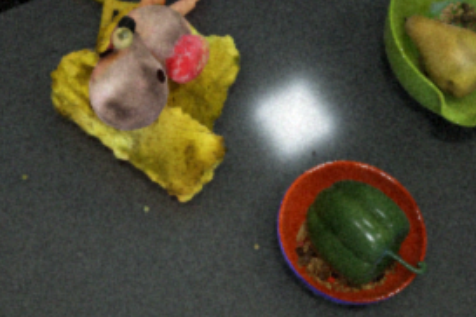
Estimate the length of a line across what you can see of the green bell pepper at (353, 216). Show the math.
Actual size ≈ 9.1 cm
Opposite edges: (339, 181), (377, 276)
Size in the image = √((377 - 339)² + (276 - 181)²) = 102 px
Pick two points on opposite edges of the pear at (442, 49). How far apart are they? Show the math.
Actual size ≈ 5.7 cm
Opposite edges: (425, 67), (465, 28)
Size in the image = √((465 - 425)² + (67 - 28)²) = 56 px
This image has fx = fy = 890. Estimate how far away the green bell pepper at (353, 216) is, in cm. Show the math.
Distance from the camera = focal length × actual size / size in the image = 890 × 9.1 / 102 = 79.4 cm
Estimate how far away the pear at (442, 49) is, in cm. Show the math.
Distance from the camera = focal length × actual size / size in the image = 890 × 5.7 / 56 = 90.6 cm
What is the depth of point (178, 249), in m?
0.860
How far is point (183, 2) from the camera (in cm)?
96.3
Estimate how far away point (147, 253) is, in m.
0.858
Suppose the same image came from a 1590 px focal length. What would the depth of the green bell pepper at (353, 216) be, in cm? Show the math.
Distance from the camera = focal length × actual size / size in the image = 1590 × 9.1 / 102 = 141.9 cm
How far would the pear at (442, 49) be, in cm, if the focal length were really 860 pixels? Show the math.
Distance from the camera = focal length × actual size / size in the image = 860 × 5.7 / 56 = 87.5 cm
